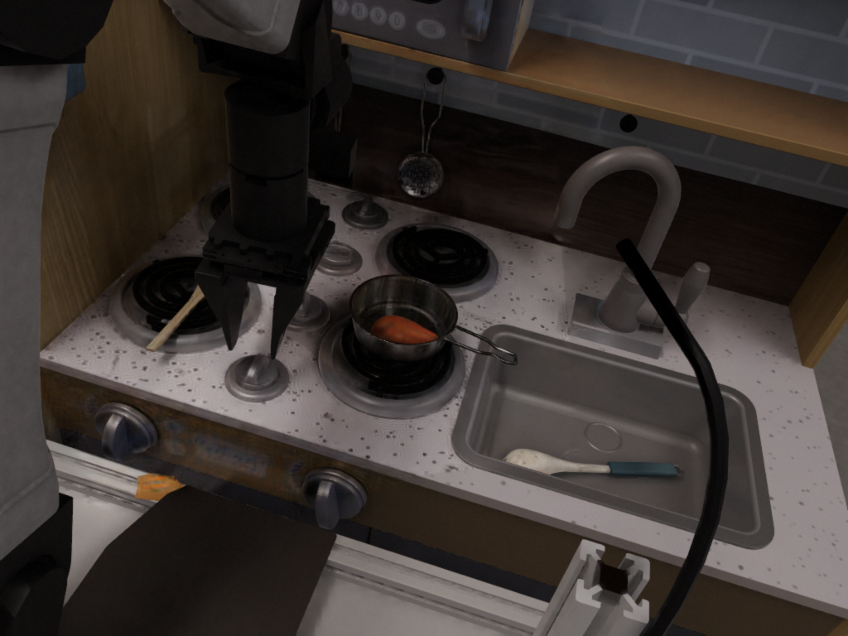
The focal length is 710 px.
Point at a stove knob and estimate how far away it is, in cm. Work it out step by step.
Pixel: (258, 368)
Endpoints: (236, 381), (276, 366)
Span in pixels = √((276 - 236)² + (381 - 366)²) = 43 px
Actual span ≈ 3.6 cm
Depth = focal length · actual span / span in pixels = 710 · 3.6 / 43 = 59.4 cm
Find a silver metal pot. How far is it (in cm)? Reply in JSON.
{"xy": [437, 305], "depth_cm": 66.9}
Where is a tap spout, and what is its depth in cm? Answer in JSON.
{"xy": [658, 220], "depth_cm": 63.6}
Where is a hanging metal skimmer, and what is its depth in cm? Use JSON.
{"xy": [437, 180], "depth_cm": 81.7}
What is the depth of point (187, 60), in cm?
69.7
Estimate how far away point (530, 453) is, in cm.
65.3
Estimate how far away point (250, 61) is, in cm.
46.0
